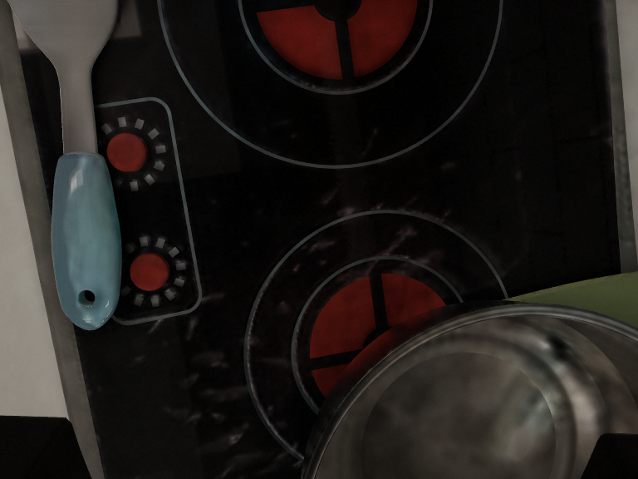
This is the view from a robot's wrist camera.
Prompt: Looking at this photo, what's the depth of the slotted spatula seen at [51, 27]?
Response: 16.0 centimeters.

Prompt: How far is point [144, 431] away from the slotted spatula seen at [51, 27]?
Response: 12.6 centimeters.

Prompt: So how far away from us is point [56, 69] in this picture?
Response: 16.1 centimeters.

